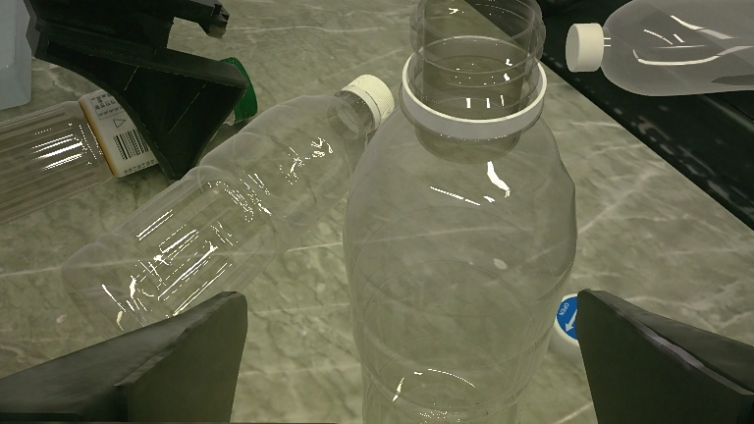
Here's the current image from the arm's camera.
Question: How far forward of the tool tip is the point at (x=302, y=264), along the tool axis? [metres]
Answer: ~0.172 metres

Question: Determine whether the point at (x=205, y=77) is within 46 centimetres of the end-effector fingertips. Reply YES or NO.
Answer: YES

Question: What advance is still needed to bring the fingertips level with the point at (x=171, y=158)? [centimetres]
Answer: ~19.7 centimetres

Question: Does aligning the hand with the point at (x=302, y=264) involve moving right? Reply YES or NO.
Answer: NO

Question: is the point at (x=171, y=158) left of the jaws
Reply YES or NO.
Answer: YES

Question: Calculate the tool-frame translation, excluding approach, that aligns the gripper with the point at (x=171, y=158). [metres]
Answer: left: 0.125 metres, up: 0.047 metres

